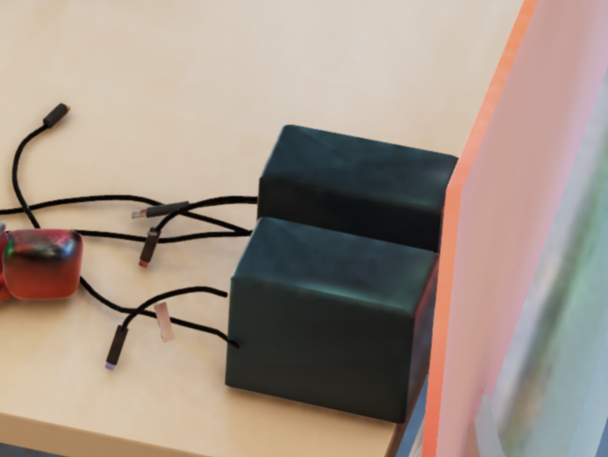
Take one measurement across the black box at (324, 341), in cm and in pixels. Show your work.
Physical size ~ 12.2 cm
Endpoints: (312, 405), (347, 233)
Apparent size = sqrt((347 - 312)**2 + (405 - 233)**2) = 176 px
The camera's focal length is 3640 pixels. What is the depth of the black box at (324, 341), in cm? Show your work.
Distance = focal length * physical size / apparent size = 3640 * 12.2 / 176 = 252.3 cm
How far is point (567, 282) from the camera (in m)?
2.598
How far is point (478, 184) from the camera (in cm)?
218.6
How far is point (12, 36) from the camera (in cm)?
291.2
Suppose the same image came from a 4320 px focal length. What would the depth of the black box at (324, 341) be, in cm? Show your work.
Distance = focal length * physical size / apparent size = 4320 * 12.2 / 176 = 299.5 cm
